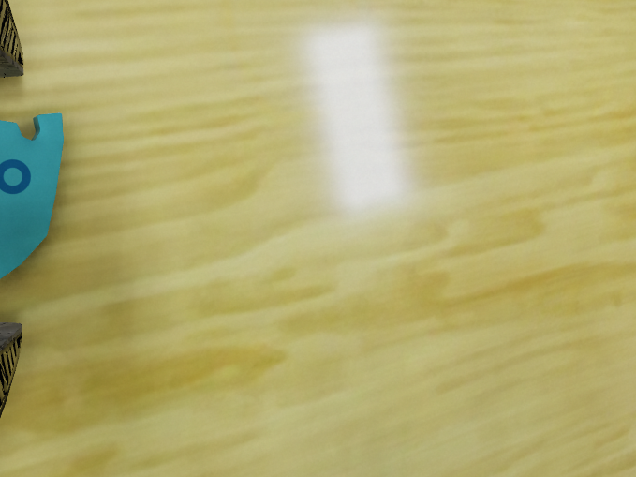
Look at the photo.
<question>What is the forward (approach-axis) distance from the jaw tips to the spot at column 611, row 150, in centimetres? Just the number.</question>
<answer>16.6</answer>
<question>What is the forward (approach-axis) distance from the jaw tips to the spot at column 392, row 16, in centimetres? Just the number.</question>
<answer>9.1</answer>
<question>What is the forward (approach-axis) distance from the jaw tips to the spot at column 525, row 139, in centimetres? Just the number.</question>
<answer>13.3</answer>
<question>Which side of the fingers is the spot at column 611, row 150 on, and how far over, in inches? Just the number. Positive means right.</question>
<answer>8.6</answer>
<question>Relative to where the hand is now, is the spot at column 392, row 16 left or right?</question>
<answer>right</answer>
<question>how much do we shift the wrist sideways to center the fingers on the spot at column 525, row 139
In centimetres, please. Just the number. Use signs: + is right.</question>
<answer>17.0</answer>
